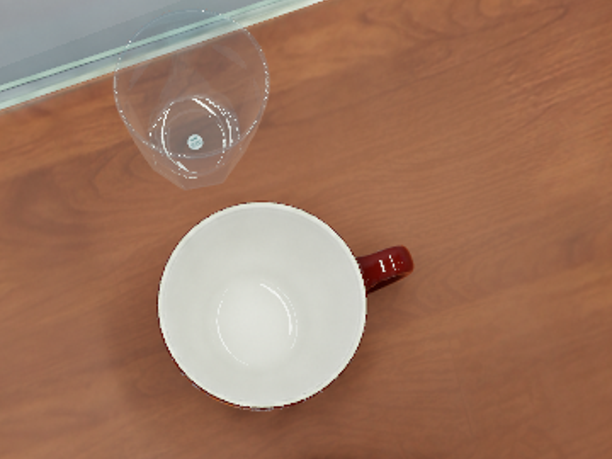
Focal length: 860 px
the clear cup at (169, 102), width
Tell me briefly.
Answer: Best guess: 86 millimetres.
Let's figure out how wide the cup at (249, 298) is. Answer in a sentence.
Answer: I'd say 111 millimetres.
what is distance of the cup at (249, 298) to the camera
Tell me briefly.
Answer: 533 millimetres, roughly.
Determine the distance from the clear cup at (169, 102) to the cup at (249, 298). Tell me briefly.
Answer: Approximately 133 millimetres.
